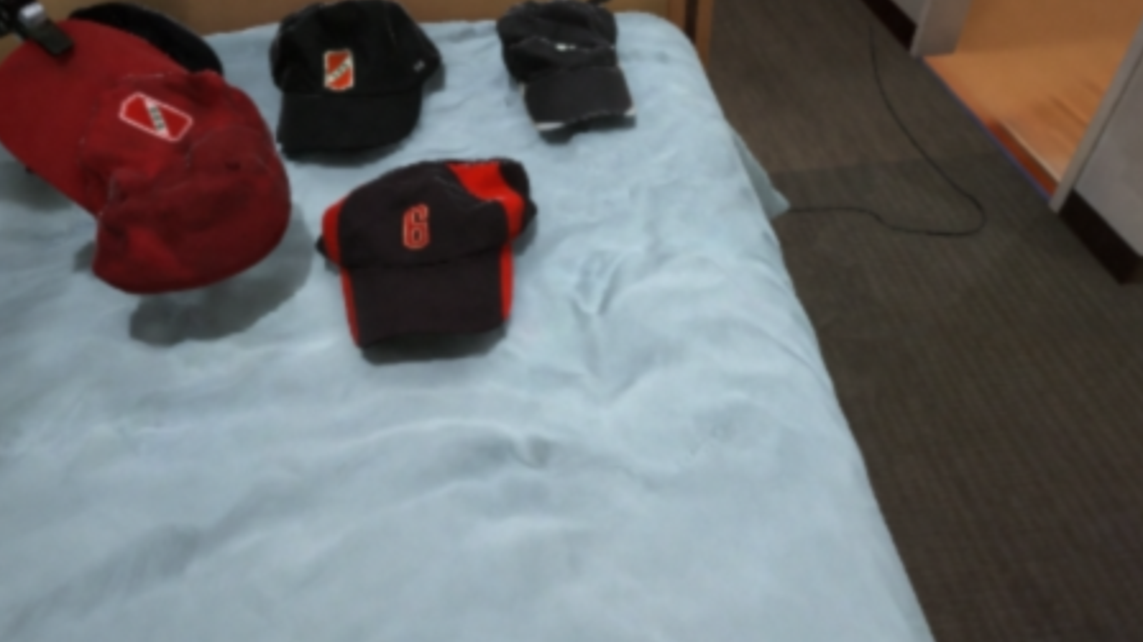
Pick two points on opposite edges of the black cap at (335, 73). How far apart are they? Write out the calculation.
Physical span ≈ 19.9 cm
Edges: (273, 78), (437, 67)
Apparent span = √((437 - 273)² + (78 - 67)²) = 164 px
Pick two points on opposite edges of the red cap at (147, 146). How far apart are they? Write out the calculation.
Physical span ≈ 16.1 cm
Edges: (72, 201), (232, 87)
Apparent span = √((232 - 72)² + (201 - 87)²) = 196 px
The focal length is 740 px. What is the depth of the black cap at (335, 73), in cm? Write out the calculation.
Depth = focal length × physical span / apparent span = 740 × 19.9 / 164 = 89.8 cm
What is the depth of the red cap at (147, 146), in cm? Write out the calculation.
Depth = focal length × physical span / apparent span = 740 × 16.1 / 196 = 60.8 cm
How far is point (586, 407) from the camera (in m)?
0.591
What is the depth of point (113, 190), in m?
0.595
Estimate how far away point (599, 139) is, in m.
0.832
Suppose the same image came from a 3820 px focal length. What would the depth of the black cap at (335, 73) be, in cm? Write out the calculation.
Depth = focal length × physical span / apparent span = 3820 × 19.9 / 164 = 463.5 cm
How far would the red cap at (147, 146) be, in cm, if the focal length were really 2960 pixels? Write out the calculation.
Depth = focal length × physical span / apparent span = 2960 × 16.1 / 196 = 243.1 cm
